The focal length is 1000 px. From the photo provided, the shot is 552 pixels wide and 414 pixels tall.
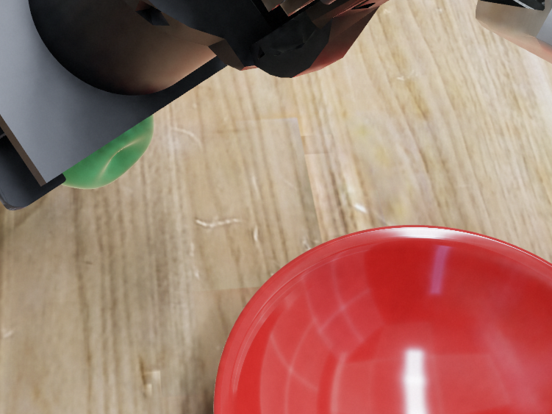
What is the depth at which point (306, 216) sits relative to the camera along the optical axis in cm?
48.0

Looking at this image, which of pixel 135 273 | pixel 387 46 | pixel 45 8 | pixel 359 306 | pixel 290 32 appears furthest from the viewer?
pixel 387 46

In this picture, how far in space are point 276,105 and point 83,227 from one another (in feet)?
0.405

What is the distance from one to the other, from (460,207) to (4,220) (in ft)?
0.714

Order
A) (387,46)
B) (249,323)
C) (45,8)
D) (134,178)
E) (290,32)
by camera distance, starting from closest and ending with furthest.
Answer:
(290,32) < (45,8) < (249,323) < (134,178) < (387,46)

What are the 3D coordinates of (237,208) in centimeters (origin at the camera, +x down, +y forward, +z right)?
(0.1, 48.0, -1.8)

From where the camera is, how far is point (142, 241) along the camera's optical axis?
1.523 ft

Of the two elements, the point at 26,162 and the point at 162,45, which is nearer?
the point at 162,45

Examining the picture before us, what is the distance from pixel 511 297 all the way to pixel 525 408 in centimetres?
4.4

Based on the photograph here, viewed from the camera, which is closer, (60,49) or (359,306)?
(60,49)

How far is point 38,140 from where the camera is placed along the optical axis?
0.277 m

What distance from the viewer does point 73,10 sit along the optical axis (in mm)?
258

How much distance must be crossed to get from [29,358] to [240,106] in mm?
176

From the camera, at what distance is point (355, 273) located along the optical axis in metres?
0.406

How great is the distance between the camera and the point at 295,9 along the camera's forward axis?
0.190m

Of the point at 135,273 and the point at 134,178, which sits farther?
the point at 134,178

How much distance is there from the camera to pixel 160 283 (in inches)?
17.73

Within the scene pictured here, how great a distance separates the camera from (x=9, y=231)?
1.518ft

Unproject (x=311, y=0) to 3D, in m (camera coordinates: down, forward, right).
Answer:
(-0.038, 0.184, 0.006)

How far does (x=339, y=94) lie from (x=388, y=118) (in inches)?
1.16

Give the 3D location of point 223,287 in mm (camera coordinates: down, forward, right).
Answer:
(36, 451, -24)

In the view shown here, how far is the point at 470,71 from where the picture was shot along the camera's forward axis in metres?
0.549
